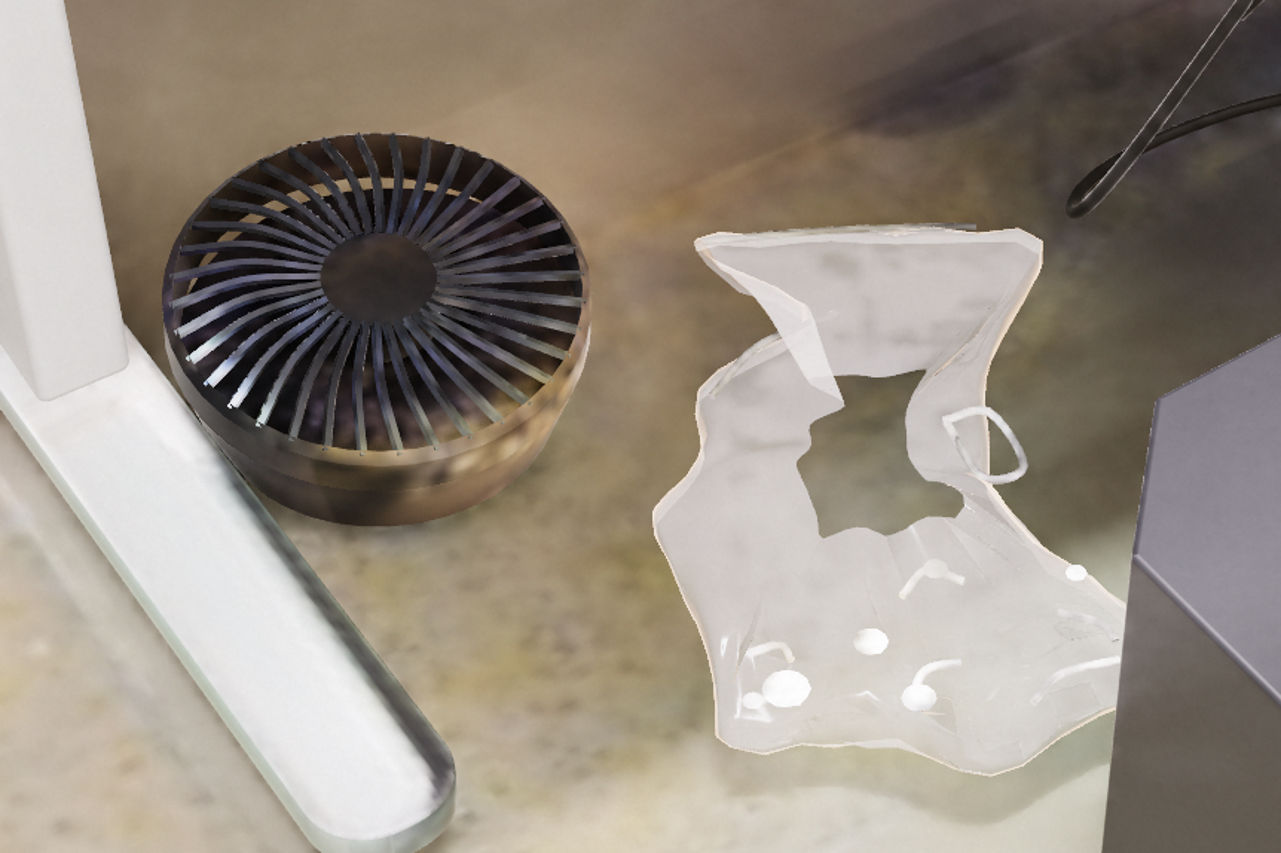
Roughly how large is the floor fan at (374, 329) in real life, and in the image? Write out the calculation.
True span ≈ 20.4 cm
Edge pixels: (163, 329), (589, 329)
Span in the image = 589 − 163 = 426 px
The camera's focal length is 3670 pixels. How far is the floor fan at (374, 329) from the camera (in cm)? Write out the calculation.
Depth = focal length × true span / span in the image = 3670 × 20.4 / 426 = 175.7 cm
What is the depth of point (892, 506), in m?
1.785
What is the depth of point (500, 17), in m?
2.042
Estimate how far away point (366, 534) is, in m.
1.774
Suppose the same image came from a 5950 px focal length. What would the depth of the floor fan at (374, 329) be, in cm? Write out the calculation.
Depth = focal length × true span / span in the image = 5950 × 20.4 / 426 = 284.9 cm
